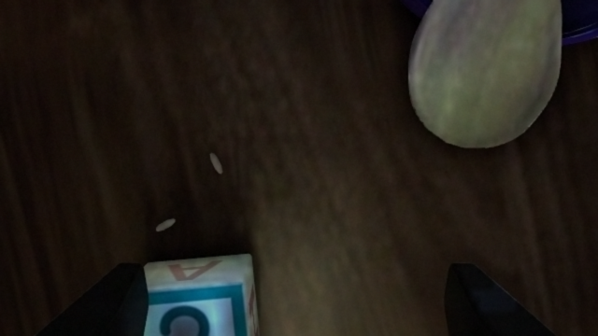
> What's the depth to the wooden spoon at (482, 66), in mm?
149 millimetres.
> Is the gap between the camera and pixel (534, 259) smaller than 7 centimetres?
No.
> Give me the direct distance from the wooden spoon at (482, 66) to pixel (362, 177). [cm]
4.4 centimetres.
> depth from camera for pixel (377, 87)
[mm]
166 millimetres.
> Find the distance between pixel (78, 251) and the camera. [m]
0.168 metres.
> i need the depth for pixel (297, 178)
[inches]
6.6 inches.
